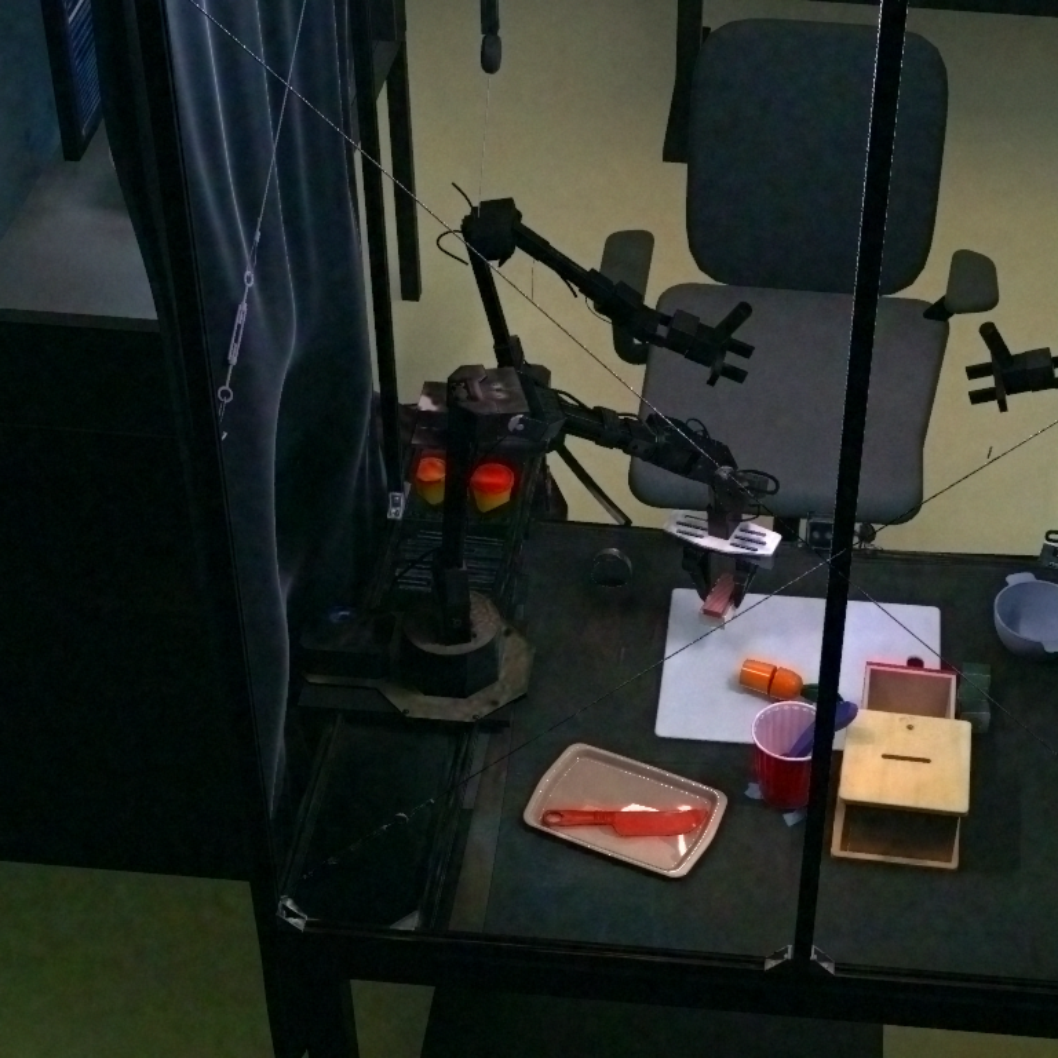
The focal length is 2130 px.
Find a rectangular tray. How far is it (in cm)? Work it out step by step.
Pixel: (590, 780)
Opposite edges: (541, 778), (712, 840)
Size in the image = √((712 - 541)² + (840 - 778)²) = 182 px
True size ≈ 22.9 cm
Depth = focal length × true size / size in the image = 2130 × 22.9 / 182 = 268.0 cm
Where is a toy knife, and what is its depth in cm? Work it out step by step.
Pixel: (652, 828)
Opposite edges: (544, 823), (702, 822)
Size in the image = √((702 - 544)² + (823 - 822)²) = 158 px
True size ≈ 19.2 cm
Depth = focal length × true size / size in the image = 2130 × 19.2 / 158 = 258.8 cm
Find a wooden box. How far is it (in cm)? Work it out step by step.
Pixel: (905, 725)
Opposite edges: (843, 759), (969, 773)
Size in the image = √((969 - 843)² + (773 - 759)²) = 127 px
True size ≈ 15.1 cm
Depth = focal length × true size / size in the image = 2130 × 15.1 / 127 = 253.3 cm
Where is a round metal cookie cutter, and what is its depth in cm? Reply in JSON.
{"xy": [612, 598], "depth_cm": 287.1}
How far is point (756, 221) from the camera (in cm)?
372.1
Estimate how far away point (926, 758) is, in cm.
253.6
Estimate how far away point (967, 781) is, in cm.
251.0
